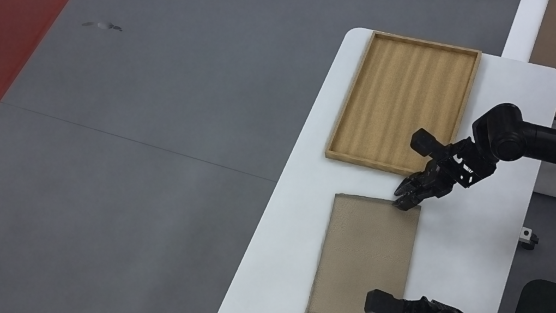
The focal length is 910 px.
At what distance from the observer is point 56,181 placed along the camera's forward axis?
3389 mm

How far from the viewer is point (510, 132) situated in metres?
1.932

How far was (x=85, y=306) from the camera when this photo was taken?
3078mm

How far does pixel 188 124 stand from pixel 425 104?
4.281ft

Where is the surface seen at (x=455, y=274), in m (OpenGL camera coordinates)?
(0.408, -0.271, -2.093)

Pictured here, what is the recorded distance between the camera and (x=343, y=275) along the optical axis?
2112 millimetres

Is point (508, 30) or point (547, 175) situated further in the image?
point (508, 30)

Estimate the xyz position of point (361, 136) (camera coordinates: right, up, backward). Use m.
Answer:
(0.213, 0.051, -2.334)

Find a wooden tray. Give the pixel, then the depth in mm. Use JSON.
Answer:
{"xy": [399, 40], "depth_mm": 2489}

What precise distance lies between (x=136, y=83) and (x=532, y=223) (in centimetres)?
160.6

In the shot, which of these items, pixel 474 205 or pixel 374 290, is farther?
pixel 474 205

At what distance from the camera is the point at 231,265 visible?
10.128ft

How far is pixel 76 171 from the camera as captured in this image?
11.165ft

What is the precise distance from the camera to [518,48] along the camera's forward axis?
286.8cm

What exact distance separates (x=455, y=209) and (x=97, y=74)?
1923mm

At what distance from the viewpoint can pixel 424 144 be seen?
6.640ft

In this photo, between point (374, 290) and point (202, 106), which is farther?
point (202, 106)

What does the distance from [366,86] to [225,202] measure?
0.977 metres
